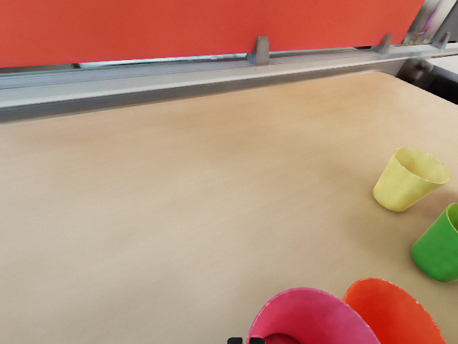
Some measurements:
<question>Could you figure out which of the green plastic cup seen at column 451, row 256 and the yellow plastic cup seen at column 408, row 179 is farther away?</question>
<answer>The yellow plastic cup.</answer>
<question>Please tell me how long the yellow plastic cup seen at column 408, row 179 is.</question>
<answer>98 mm or so.</answer>
